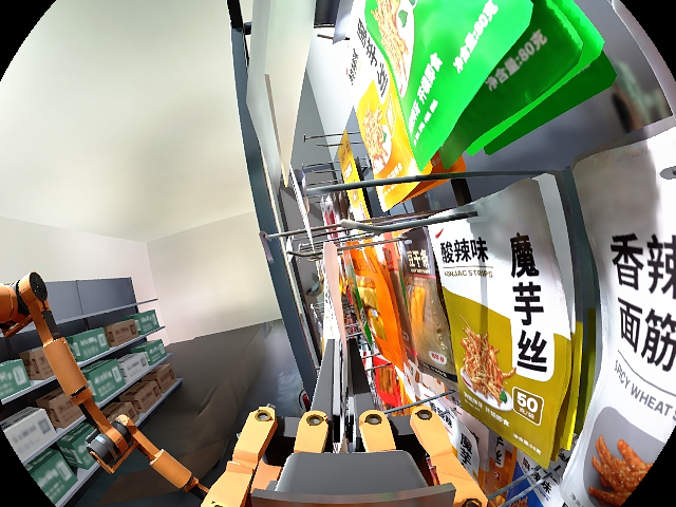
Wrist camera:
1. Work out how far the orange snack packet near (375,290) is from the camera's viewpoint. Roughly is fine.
46 centimetres
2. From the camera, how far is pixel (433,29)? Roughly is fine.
9 centimetres
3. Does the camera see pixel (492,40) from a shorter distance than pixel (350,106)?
yes
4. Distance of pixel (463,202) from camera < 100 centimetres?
yes
